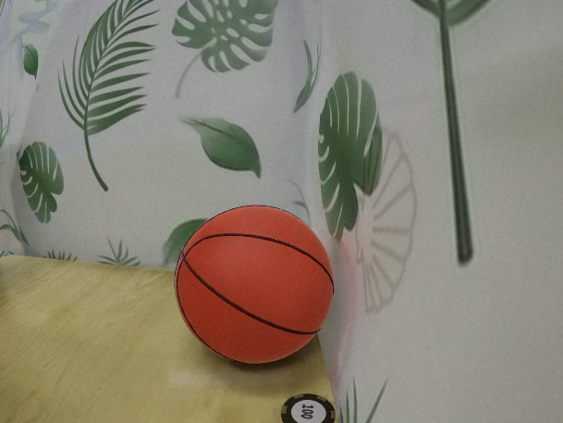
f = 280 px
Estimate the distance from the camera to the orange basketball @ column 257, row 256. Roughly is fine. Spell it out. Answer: Eighteen centimetres.
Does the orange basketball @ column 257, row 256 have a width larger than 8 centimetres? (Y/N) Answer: Y.
